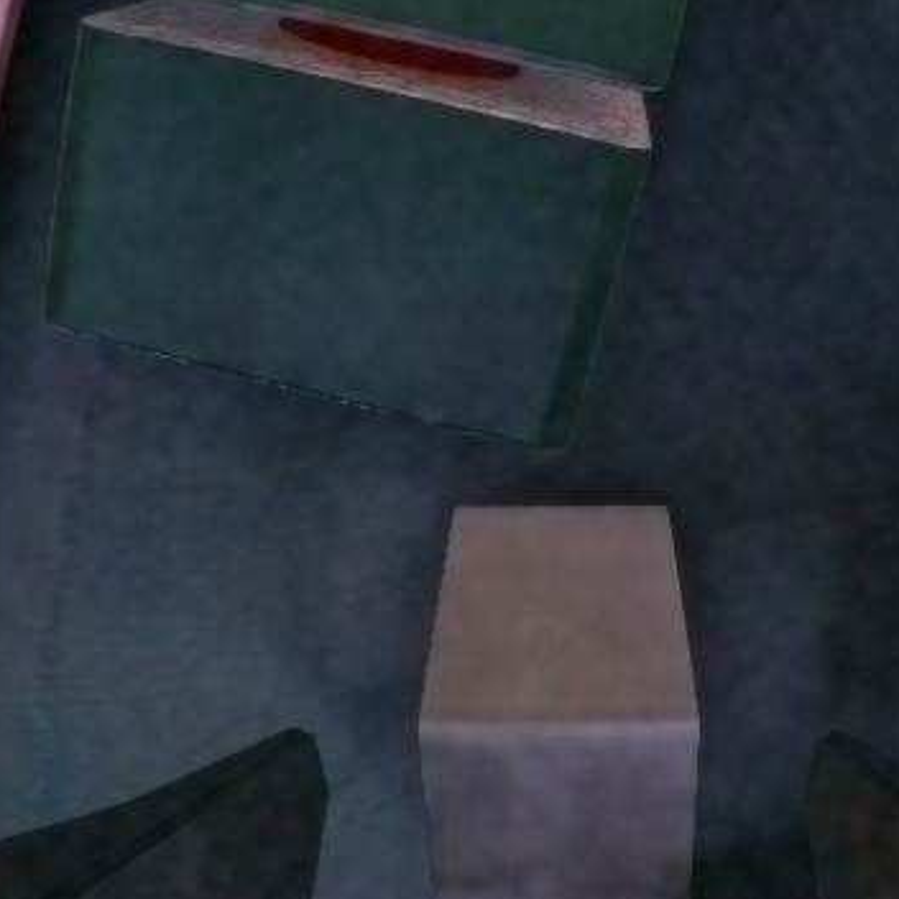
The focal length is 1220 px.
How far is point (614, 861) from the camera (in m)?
0.092
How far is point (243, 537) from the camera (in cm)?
12.4
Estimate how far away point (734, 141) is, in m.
0.111
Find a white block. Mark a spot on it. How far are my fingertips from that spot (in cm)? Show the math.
Where the fingertips would meet: at (565, 766), depth ≈ 12.1 cm
White block: at (529, 724), depth ≈ 8.8 cm
Forward = object depth - fingertip depth = 8.8 - 12.1 = -3.3 cm
Right of the fingertips ≈ -0.2 cm
Down from the fingertips ≈ -1.7 cm
Straight-line distance = √(forward² + right² + down²) = √((-3.3)² + (-0.2)² + (-1.7)²) = 3.7 cm
